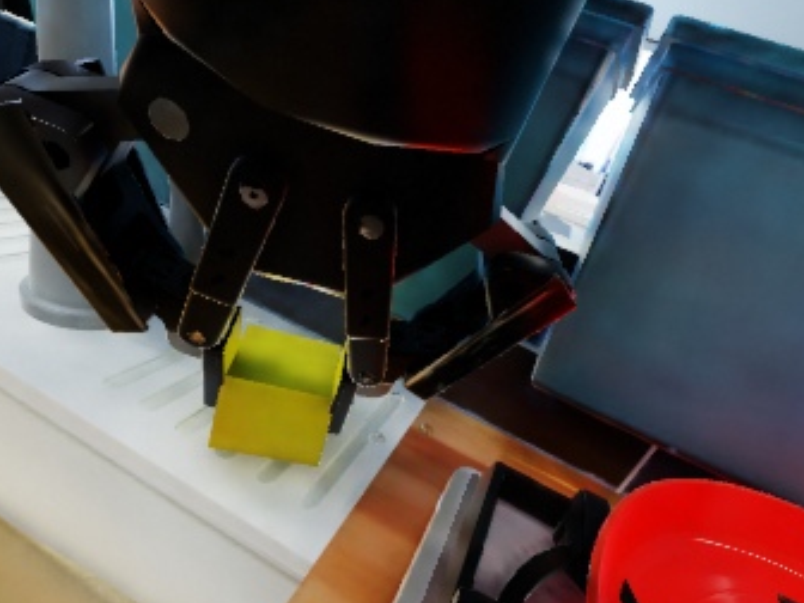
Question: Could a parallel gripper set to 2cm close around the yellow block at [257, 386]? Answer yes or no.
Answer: No.

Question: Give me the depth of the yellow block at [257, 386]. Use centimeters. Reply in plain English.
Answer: The camera is 15.4cm from the yellow block at [257, 386].

